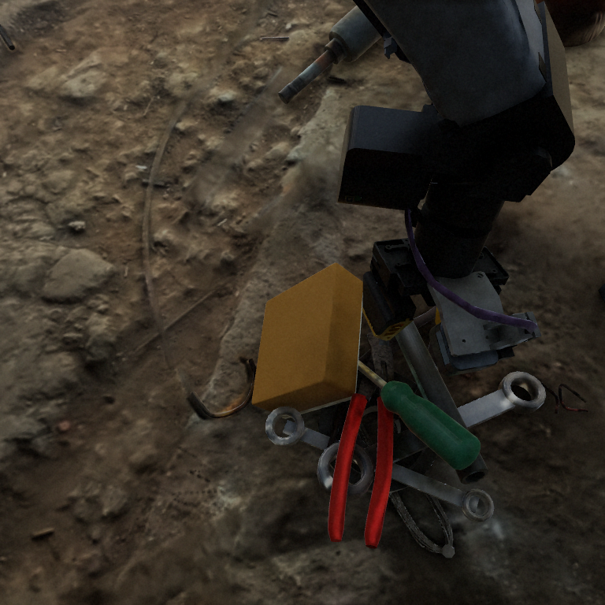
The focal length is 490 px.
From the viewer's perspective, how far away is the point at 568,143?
27.5 cm

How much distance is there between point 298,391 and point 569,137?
31.5cm

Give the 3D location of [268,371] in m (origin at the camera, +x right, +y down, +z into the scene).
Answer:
(-0.036, 0.073, 0.517)

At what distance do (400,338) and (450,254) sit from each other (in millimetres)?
150

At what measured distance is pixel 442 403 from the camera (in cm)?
44.9

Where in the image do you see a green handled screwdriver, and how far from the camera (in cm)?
(433, 418), 41.4 cm

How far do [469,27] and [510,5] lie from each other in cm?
2.1

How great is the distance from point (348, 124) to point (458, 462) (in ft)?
0.898

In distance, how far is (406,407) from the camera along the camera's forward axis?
436 millimetres

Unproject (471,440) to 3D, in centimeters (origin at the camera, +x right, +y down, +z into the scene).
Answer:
(13.5, 11.1, 39.1)

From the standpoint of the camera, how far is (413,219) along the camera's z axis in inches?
16.12

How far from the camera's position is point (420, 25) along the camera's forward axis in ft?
0.748

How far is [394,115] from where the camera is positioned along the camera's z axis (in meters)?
0.330

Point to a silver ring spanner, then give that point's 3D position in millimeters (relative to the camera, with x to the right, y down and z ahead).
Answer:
(498, 406), at (198, 105, 495)

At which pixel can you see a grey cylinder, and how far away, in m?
(354,24), 0.689 m

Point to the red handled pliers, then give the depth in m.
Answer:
(339, 518), 0.402 m

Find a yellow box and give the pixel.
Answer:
(290,350)

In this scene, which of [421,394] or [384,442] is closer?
[384,442]

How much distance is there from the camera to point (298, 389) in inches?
18.79

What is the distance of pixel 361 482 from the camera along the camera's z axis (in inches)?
17.09

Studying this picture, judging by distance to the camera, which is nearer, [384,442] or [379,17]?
[379,17]

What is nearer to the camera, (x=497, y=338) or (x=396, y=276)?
(x=497, y=338)
